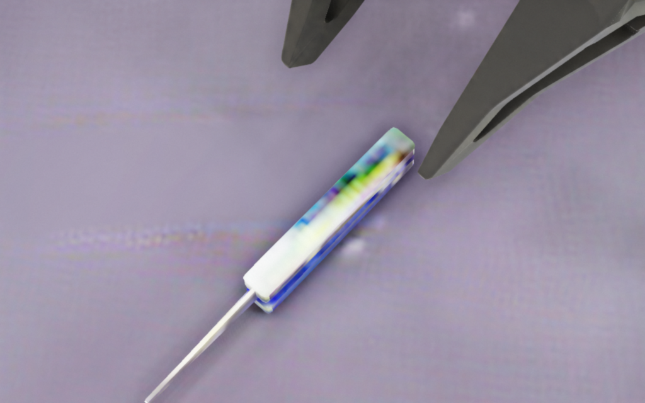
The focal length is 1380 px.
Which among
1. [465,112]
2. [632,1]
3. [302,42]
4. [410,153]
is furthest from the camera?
[410,153]

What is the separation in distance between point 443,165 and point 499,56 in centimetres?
4.0

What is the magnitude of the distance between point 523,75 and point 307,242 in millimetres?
86

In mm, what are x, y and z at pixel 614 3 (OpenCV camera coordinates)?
(62, -42, 296)

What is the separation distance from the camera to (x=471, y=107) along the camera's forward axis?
0.33 m

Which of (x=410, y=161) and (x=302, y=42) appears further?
(x=410, y=161)

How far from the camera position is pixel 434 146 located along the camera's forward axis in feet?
1.14

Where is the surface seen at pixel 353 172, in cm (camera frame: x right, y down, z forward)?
(0.8, -0.8, 38.3)

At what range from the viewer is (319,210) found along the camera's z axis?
1.244 ft

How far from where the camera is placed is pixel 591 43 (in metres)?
0.31

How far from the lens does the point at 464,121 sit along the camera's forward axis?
1.104 feet

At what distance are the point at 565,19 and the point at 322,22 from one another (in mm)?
79

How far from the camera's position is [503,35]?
0.32 metres

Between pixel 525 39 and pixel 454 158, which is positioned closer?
pixel 525 39

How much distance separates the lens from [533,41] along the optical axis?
0.31 m

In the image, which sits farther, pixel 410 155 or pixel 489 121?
pixel 410 155

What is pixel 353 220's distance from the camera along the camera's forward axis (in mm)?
388

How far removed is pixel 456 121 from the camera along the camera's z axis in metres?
0.34

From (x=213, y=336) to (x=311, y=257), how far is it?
35 mm

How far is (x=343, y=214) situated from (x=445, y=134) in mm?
48

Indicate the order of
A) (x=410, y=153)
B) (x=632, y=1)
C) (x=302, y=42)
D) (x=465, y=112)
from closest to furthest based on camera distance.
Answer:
(x=632, y=1) < (x=465, y=112) < (x=302, y=42) < (x=410, y=153)

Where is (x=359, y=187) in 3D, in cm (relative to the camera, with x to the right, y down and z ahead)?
(1.0, -0.4, 38.1)

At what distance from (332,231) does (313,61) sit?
4.7 centimetres
